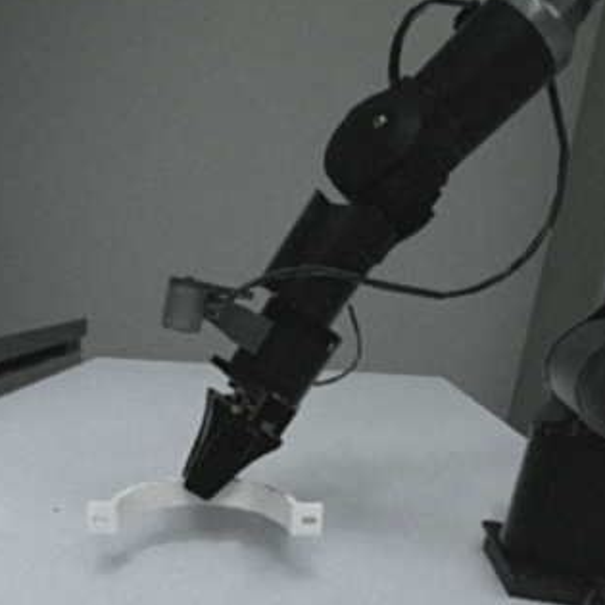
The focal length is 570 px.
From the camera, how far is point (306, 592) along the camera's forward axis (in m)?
0.340

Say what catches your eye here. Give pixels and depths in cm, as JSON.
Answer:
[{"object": "white pipe clamp", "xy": [283, 511], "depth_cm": 35.8}]

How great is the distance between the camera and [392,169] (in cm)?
39.0

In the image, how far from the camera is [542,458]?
39.2 centimetres

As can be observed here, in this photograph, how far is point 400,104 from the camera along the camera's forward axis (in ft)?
1.302

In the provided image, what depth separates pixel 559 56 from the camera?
396mm

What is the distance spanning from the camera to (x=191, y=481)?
0.375 m

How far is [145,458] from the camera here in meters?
0.571

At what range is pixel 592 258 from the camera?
2.058 metres
